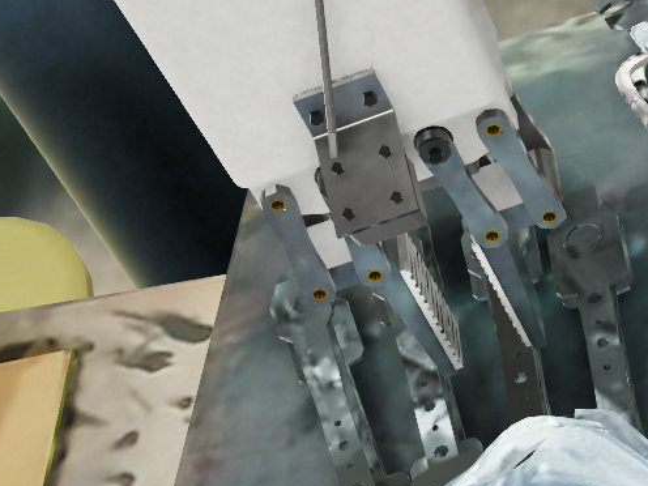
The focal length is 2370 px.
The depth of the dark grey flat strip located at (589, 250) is 89.1cm.
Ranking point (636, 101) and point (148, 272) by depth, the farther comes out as point (148, 272).
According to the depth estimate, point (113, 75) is 132.1cm from the camera.
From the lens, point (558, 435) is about 74.9cm away.
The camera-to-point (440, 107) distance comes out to 74.3cm.
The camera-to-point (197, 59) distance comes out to 72.4cm.
